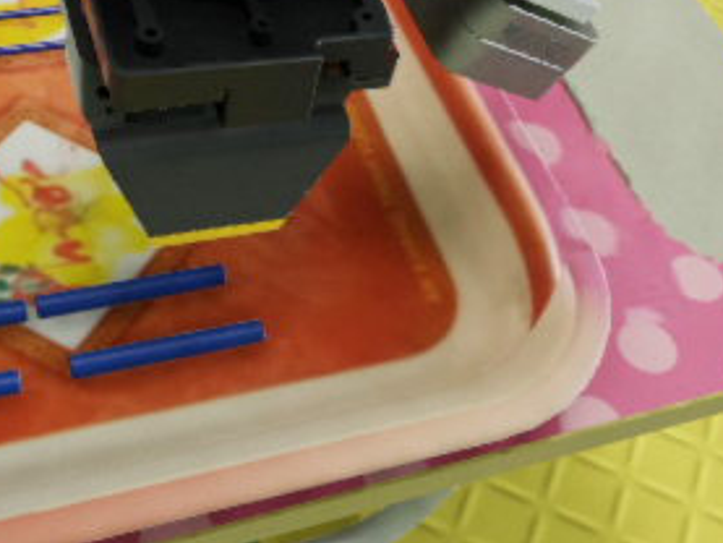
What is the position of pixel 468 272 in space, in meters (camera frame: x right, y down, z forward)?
(0.034, 0.000, 0.335)

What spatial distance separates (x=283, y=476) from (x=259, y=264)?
0.283 feet

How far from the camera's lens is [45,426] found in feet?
0.927

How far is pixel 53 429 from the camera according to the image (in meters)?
0.282

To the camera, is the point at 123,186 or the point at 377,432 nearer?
the point at 123,186

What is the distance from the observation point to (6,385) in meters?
0.282

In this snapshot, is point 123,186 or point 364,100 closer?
point 123,186

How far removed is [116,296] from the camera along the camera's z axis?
0.304m

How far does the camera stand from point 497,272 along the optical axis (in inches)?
13.07

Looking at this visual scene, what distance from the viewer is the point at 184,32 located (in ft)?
0.690

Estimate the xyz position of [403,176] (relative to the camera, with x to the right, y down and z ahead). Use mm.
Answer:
(14, -32, 357)

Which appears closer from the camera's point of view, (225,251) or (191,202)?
(191,202)

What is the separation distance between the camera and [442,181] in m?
0.355

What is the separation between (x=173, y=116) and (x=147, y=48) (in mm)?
37

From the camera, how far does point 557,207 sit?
1.067 feet

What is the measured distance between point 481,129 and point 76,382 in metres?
0.152

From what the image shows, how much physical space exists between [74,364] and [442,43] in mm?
131

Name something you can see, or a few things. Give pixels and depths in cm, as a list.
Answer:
- blue rod (6, 311): 29.5 cm
